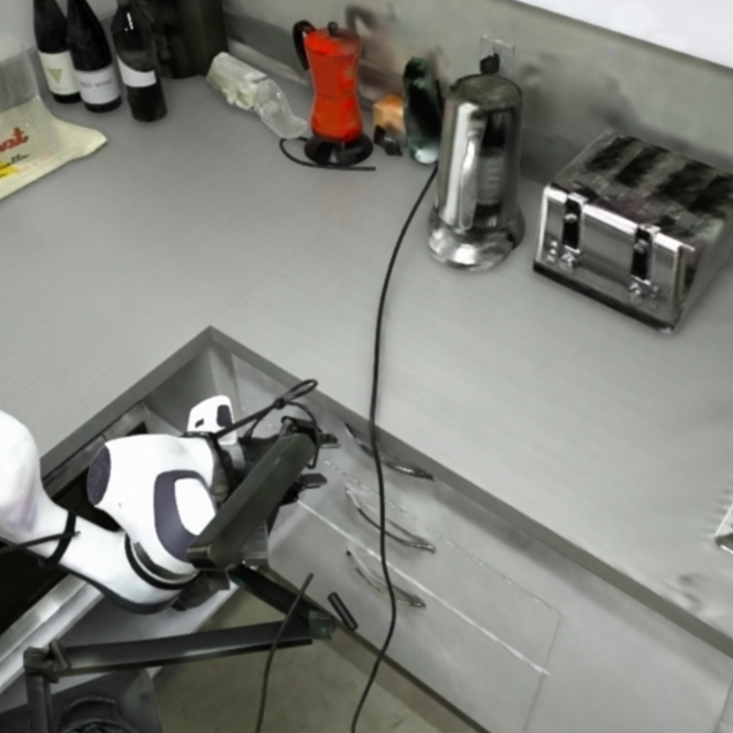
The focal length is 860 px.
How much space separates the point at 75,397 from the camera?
1.263 m

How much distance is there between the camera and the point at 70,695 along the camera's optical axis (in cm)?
101.3

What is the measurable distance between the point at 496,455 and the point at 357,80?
36.32 inches

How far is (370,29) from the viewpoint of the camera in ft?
5.453

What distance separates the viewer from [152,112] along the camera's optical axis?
1739 mm

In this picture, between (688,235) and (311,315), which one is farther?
(311,315)

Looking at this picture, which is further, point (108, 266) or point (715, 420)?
point (108, 266)

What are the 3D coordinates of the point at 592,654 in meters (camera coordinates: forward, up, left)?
(1.280, -0.429, -0.338)

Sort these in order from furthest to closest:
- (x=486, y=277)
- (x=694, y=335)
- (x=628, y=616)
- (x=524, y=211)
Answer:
(x=524, y=211) → (x=486, y=277) → (x=694, y=335) → (x=628, y=616)

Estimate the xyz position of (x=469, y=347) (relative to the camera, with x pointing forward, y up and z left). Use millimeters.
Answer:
(1319, 29, -159)

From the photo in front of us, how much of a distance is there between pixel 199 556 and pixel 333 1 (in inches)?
50.40

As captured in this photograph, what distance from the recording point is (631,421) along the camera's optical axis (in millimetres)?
1218

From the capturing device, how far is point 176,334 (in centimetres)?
134.6

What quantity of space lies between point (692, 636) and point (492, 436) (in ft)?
1.181

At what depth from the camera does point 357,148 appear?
1.644 metres

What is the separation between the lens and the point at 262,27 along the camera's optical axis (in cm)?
182.5

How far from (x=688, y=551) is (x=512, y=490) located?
0.231 m
